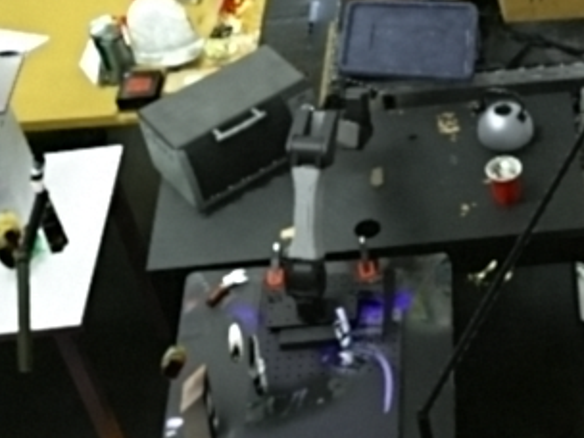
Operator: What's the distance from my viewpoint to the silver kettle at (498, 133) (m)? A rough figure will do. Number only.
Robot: 3.5
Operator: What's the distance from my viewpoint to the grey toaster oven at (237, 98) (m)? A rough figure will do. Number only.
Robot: 3.5
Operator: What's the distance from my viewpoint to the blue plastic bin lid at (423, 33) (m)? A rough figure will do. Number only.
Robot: 3.7
